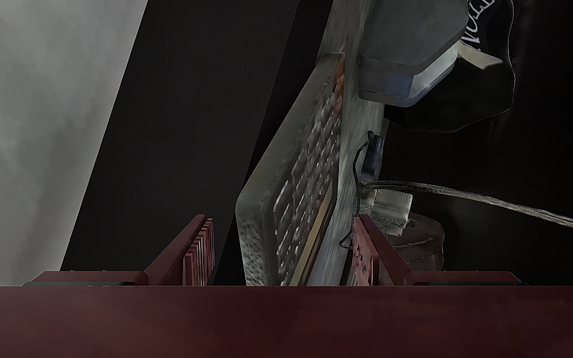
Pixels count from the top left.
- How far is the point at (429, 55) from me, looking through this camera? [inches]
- 13.9 in
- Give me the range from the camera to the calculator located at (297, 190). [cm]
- 20.4 cm
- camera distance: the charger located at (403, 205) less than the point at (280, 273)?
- no
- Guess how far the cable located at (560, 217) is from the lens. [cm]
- 52.3 cm
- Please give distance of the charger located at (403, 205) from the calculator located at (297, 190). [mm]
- 459 mm
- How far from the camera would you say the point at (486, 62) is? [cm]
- 71.2 cm
